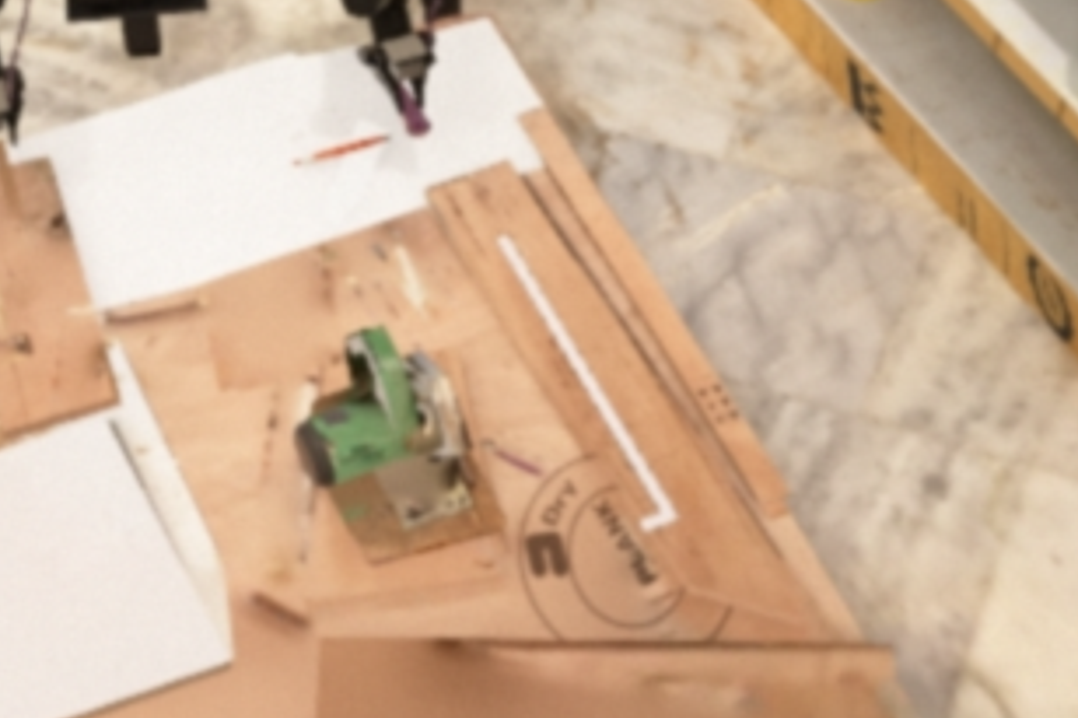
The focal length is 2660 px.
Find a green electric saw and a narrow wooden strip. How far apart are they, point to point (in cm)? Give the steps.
Green electric saw: pixel (376, 429), depth ~ 336.5 cm
Narrow wooden strip: pixel (701, 390), depth ~ 355.1 cm
Difference in the image plane ~ 43.5 cm
Depth difference = 355.1 - 336.5 = 18.6 cm
Total distance = sqrt(difference in the image plane**2 + depth difference**2) = sqrt(43.5**2 + 18.6**2) = 47.3 cm
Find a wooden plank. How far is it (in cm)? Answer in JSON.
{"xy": [747, 579], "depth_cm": 337.0}
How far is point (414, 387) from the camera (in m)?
3.38
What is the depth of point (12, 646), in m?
3.33
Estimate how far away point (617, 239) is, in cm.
369.7
